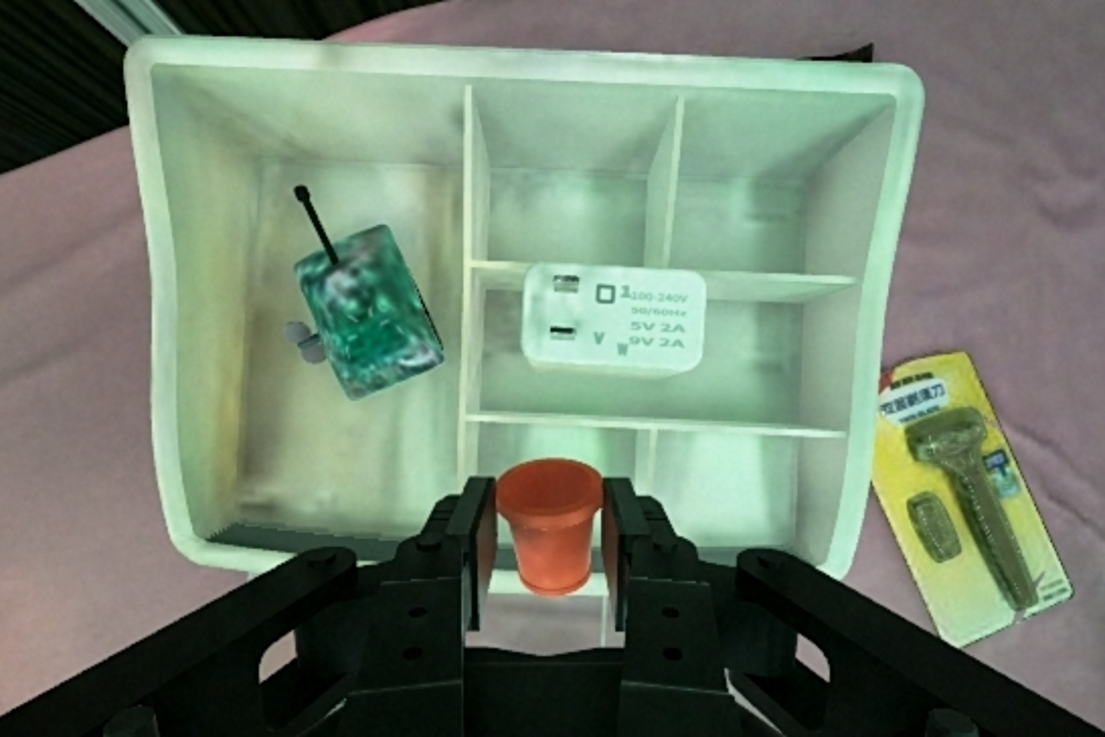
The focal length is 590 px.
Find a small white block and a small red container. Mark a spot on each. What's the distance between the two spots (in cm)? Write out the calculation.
Small white block: pixel (575, 312), depth ~ 15.8 cm
Small red container: pixel (545, 539), depth ~ 15.2 cm
Difference across the image ~ 6.0 cm
Depth difference = 15.8 - 15.2 = 0.6 cm
Distance = sqrt(difference across the image**2 + depth difference**2) = sqrt(6.0**2 + 0.6**2) = 6.0 cm
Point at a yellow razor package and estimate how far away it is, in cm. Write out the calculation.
Location: (966, 555)
Opposite edges: (896, 366), (1011, 625)
Size in the image = sqrt((1011 - 896)**2 + (625 - 366)**2) = 283 px
True size ~ 18.9 cm
Depth = focal length * true size / size in the image = 590 * 18.9 / 283 = 39.4 cm
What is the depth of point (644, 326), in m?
0.158
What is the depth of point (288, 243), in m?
0.209
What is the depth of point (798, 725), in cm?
9.5
